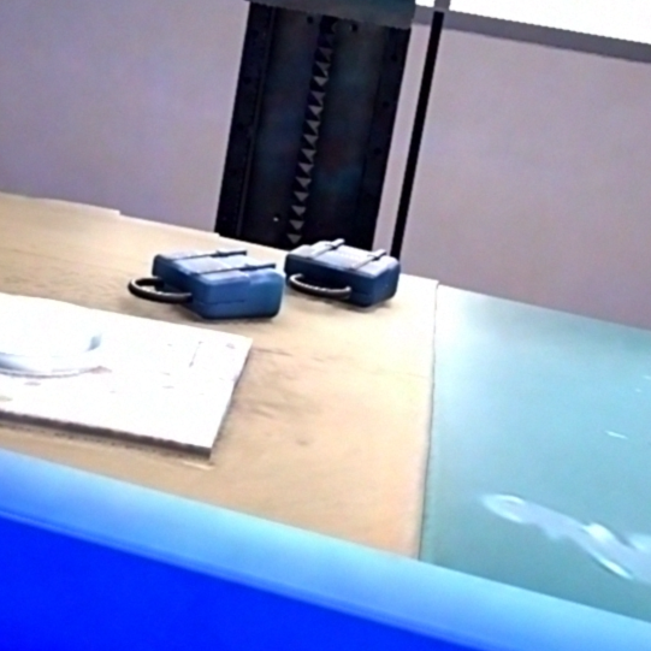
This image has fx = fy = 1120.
real distance point 6,409 to the white round cap near 54,347 (mm): 35
point 291,380 farther than point 13,568 by (mm): 225
the white round cap near 54,347 range from camera (mm): 311
point 113,428 depth value (mm): 279
point 416,644 z-depth (mm): 118
